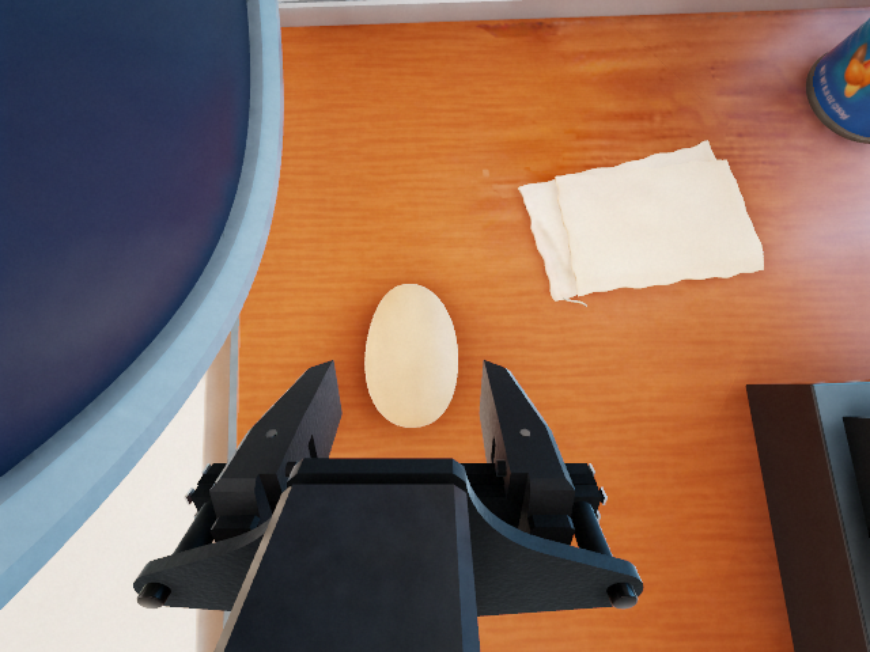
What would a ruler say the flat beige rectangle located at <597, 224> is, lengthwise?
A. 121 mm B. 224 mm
A. 121 mm
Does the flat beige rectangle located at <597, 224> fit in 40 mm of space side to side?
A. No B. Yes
A. No
